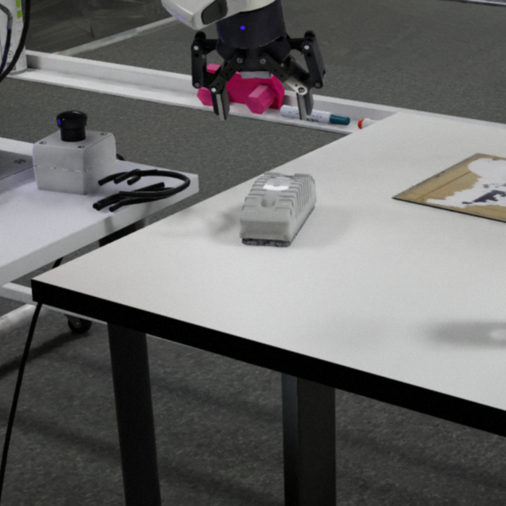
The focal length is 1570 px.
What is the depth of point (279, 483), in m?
2.725
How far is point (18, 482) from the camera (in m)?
2.748
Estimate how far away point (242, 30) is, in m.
1.670
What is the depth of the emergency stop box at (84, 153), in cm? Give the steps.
True span ≈ 10.4 cm
Edge pixels: (32, 147), (116, 157)
Span in pixels = sqrt((116 - 32)^2 + (157 - 147)^2) = 85 px
Distance = focal length * true span / span in pixels = 1570 * 10.4 / 85 = 192.1 cm
